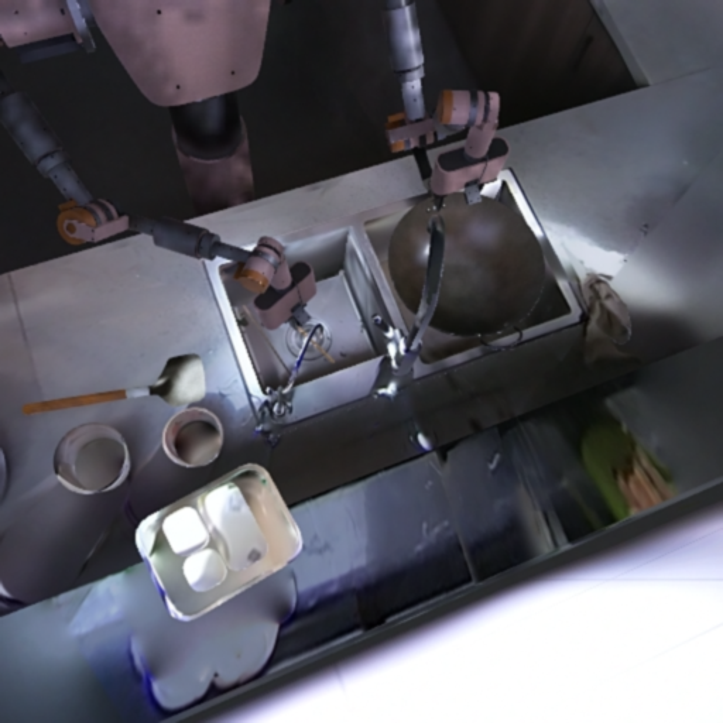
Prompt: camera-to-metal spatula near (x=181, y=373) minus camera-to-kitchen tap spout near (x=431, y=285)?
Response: 0.25 m

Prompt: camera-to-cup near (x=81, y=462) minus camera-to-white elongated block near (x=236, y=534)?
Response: 0.17 m

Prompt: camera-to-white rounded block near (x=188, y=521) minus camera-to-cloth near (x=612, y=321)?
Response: -0.34 m

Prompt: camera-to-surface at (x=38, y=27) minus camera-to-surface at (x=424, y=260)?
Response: -0.44 m

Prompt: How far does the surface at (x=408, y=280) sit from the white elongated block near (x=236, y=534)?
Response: 0.71 m

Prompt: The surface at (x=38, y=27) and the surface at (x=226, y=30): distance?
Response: 0.31 m

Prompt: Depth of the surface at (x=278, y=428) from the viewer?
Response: 1.35 m

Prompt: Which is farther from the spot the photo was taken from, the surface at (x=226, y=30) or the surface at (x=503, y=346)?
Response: the surface at (x=503, y=346)

